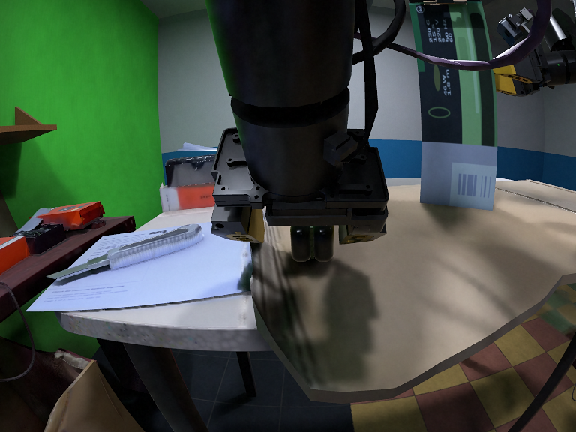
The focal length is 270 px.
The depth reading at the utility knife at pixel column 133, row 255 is 0.248 m.
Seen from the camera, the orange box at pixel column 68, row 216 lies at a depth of 0.471 m.
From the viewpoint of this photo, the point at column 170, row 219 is 0.427 m away.
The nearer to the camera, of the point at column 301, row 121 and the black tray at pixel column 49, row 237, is the point at column 301, row 121.
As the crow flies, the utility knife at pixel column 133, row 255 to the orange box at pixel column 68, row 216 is 0.412 m.
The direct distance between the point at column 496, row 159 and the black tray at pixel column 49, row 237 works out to 0.838 m.
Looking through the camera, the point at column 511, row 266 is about 0.174 m away.
